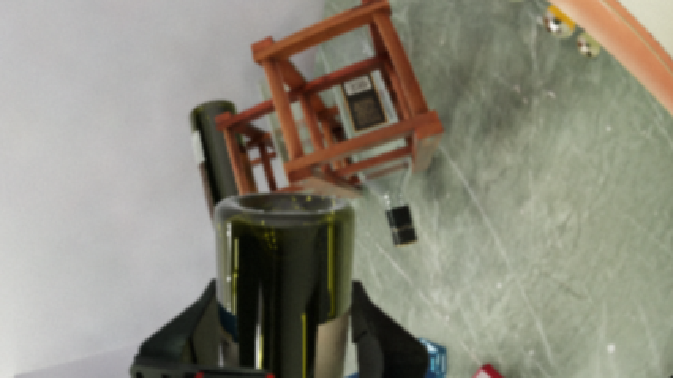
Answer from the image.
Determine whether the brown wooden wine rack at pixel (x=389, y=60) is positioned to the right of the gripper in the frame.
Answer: yep
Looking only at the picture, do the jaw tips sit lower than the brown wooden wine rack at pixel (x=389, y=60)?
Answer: Yep.
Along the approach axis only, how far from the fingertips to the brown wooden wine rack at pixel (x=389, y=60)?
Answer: 18.9 centimetres from the fingertips.
